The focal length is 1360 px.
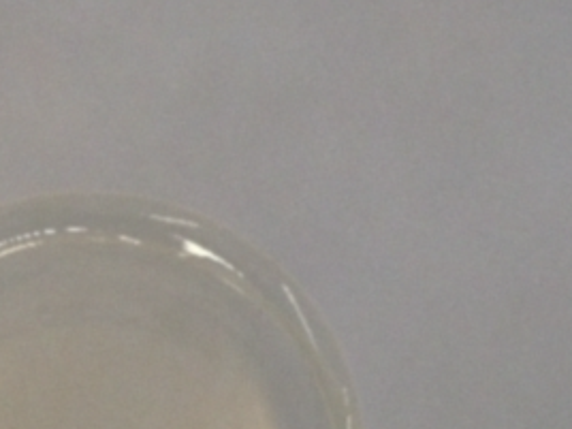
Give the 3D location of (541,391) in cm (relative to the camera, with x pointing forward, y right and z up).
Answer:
(36.6, 6.6, -4.6)

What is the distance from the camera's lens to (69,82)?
37.0 centimetres

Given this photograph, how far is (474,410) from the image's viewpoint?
0.378 meters

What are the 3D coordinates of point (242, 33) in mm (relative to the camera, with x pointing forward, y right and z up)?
(342, -11, 46)

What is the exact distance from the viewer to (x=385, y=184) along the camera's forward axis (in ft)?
1.149

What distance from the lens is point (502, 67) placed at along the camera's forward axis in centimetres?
32.1

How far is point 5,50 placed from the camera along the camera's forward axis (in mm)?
372

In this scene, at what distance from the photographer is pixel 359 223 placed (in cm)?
35.9

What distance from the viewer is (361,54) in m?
0.333

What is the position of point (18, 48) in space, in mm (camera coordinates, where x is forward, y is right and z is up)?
(370, -74, 46)

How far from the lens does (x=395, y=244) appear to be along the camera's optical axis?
0.359 m

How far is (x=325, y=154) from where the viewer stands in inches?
13.86
